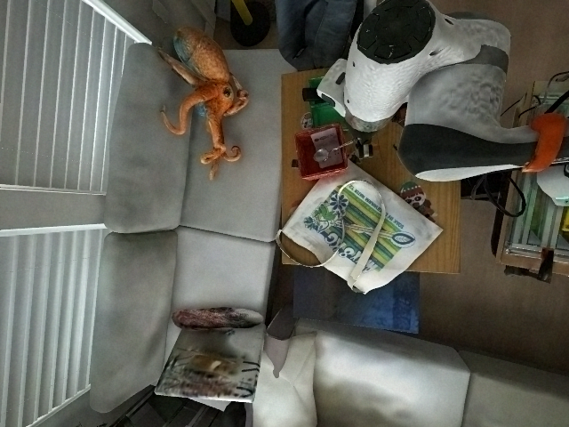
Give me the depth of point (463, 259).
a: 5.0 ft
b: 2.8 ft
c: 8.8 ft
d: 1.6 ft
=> a: 5.0 ft
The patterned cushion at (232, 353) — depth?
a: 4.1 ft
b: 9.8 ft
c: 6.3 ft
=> a: 4.1 ft
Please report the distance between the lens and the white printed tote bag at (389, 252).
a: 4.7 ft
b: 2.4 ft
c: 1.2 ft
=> b: 2.4 ft
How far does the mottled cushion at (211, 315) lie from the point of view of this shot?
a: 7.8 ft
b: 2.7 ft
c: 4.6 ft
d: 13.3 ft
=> c: 4.6 ft
